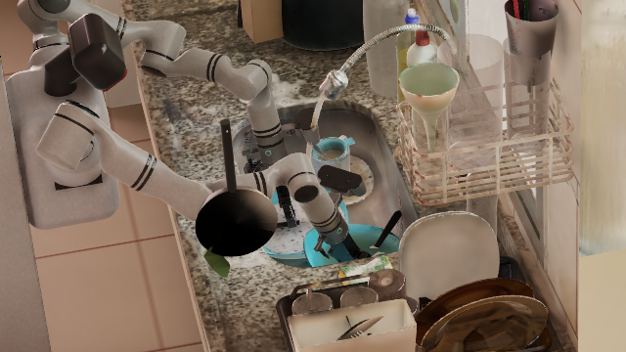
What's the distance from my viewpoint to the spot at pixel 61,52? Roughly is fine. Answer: roughly 415 centimeters
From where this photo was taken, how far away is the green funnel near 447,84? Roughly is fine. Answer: roughly 354 centimeters
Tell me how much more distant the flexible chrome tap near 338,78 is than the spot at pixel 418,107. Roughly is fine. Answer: roughly 80 centimeters
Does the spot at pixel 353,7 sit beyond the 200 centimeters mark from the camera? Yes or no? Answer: yes
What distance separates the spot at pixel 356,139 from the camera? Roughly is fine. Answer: roughly 469 centimeters
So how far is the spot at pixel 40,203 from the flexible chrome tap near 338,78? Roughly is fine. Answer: roughly 63 centimeters
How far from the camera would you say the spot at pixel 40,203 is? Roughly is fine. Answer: roughly 420 centimeters
